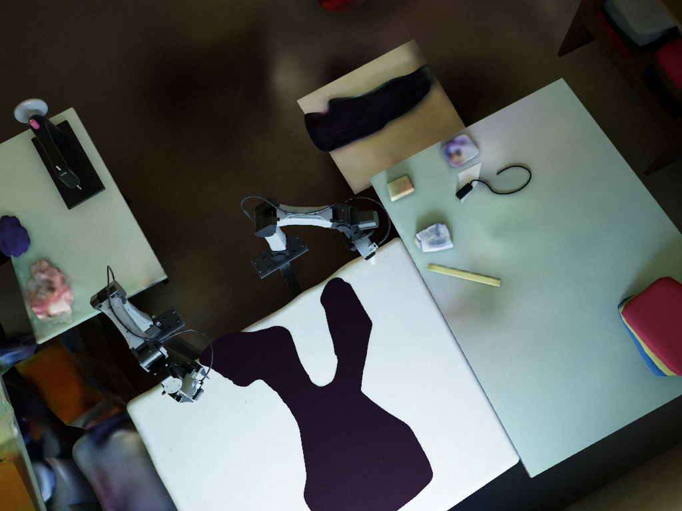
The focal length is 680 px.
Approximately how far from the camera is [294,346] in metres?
2.492

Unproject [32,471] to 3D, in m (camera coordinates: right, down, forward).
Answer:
(-1.101, 0.771, 2.422)

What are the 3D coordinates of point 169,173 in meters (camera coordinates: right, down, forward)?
(-0.926, -0.441, 3.668)

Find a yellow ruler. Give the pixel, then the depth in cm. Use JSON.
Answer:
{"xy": [435, 267], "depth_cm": 256.1}

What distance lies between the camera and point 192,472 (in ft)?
7.818

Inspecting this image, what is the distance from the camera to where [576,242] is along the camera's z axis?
255.9cm

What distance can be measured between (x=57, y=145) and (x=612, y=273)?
7.474ft

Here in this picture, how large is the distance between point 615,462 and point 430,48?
7.714 feet

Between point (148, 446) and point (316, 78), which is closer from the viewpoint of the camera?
point (148, 446)

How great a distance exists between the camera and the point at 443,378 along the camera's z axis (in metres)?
2.434

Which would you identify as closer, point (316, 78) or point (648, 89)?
point (648, 89)

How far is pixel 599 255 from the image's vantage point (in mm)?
2536

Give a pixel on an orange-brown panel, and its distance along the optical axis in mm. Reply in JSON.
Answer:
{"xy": [91, 381], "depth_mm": 2670}

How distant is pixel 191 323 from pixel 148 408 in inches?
38.97

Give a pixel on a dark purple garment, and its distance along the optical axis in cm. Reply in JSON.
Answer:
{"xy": [331, 423], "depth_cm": 240.6}

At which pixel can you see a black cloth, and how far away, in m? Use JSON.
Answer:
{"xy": [403, 93], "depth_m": 2.966}

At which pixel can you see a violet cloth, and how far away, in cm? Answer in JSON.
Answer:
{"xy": [11, 240], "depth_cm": 272.3}

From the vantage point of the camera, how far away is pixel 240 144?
3698 millimetres

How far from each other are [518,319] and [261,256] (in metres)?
0.981

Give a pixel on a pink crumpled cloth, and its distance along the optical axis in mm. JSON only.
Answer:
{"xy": [44, 280], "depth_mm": 2662}

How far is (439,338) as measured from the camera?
2477 millimetres

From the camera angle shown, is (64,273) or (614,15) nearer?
(64,273)

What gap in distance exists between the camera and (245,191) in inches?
142.40
